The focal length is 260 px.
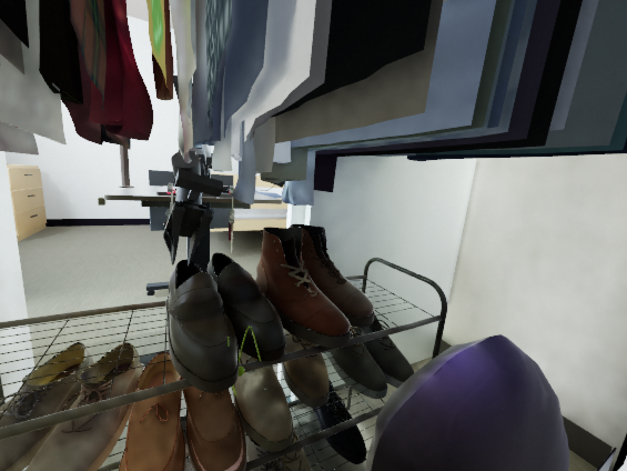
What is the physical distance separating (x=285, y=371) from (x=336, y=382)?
19.90 inches

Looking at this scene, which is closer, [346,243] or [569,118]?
[569,118]

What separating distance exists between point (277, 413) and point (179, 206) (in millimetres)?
457

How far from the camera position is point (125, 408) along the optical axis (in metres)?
0.499

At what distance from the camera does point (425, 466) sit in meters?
0.373

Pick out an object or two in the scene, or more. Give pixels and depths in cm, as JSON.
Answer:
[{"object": "dark loafer", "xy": [194, 319], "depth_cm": 43.6}, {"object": "brown boot", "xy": [277, 273], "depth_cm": 55.3}]

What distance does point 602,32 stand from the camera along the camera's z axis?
0.448m

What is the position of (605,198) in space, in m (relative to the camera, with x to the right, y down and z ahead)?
(0.880, -0.115, 0.846)

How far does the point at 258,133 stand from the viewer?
20.75 inches

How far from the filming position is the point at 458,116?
0.271 m

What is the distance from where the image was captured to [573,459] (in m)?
0.907

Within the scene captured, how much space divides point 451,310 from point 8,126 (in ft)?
4.981

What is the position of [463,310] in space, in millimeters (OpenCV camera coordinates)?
(677, 340, 1242)

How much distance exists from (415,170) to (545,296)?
636mm

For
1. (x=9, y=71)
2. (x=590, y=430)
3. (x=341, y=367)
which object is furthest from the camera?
(x=590, y=430)

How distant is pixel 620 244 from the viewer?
2.704ft

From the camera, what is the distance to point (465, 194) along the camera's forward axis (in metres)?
1.180

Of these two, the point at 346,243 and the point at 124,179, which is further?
the point at 124,179
